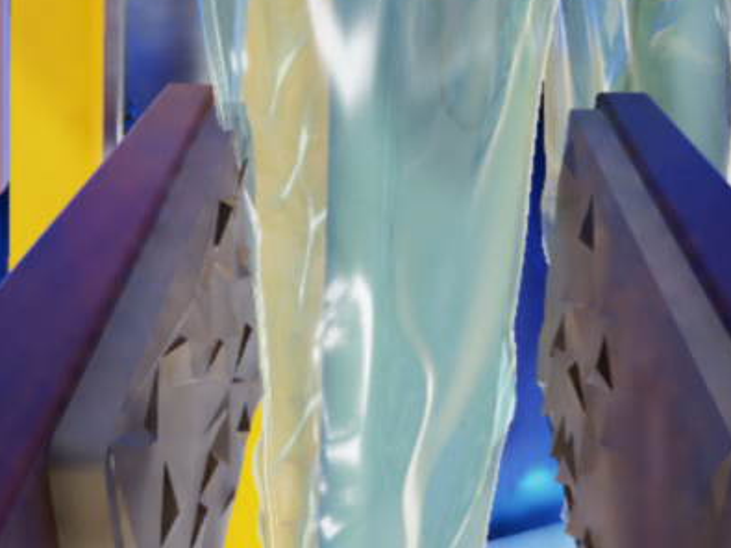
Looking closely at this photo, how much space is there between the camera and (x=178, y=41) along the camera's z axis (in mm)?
82

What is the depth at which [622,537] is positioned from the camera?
0.049m

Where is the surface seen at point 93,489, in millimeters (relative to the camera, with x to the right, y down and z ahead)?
(-9, 7, 35)

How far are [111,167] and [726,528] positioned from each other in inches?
1.43

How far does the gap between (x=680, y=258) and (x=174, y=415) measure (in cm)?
2.5

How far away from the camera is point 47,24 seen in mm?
80

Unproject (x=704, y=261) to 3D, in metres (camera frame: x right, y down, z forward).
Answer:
(0.016, -0.001, 0.046)

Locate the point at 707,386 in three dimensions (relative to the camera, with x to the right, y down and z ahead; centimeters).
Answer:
(1.3, 0.4, 3.8)

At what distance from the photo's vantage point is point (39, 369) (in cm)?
3.8

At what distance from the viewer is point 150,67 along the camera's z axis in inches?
3.28

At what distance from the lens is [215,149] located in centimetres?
6.0

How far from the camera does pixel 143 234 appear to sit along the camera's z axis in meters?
0.048

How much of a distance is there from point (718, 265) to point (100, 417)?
0.091ft

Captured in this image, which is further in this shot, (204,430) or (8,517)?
(204,430)

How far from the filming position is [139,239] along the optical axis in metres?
0.048

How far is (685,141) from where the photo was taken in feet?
0.197
